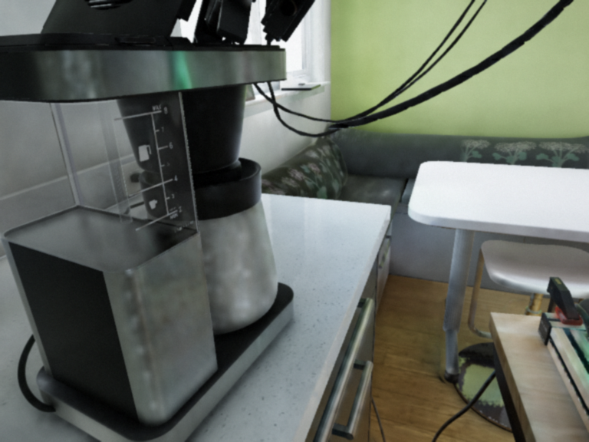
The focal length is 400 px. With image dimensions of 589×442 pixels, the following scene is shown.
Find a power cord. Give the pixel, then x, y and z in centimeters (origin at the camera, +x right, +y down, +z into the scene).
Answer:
(29, 397), at (-25.9, 17.3, 39.6)

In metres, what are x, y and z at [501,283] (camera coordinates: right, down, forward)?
(0.639, 0.193, 1.247)

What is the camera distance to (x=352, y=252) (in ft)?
2.36

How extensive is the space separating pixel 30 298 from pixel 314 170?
1.59 m

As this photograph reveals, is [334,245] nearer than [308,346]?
No

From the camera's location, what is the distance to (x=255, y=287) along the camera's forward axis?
452mm

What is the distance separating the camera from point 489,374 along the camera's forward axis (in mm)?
1648

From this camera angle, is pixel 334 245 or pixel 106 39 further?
pixel 334 245

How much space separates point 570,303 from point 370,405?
0.65 metres

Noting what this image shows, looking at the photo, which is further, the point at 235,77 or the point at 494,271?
the point at 494,271

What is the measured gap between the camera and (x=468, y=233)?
163.2 centimetres

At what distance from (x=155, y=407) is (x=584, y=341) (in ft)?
1.99

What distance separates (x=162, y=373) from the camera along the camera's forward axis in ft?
1.09

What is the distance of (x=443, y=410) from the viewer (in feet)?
4.94

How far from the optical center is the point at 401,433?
1.43m

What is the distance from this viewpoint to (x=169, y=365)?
339 millimetres

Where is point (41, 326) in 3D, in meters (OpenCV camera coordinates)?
(-0.231, 0.096, 0.370)

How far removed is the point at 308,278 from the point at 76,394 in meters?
0.35
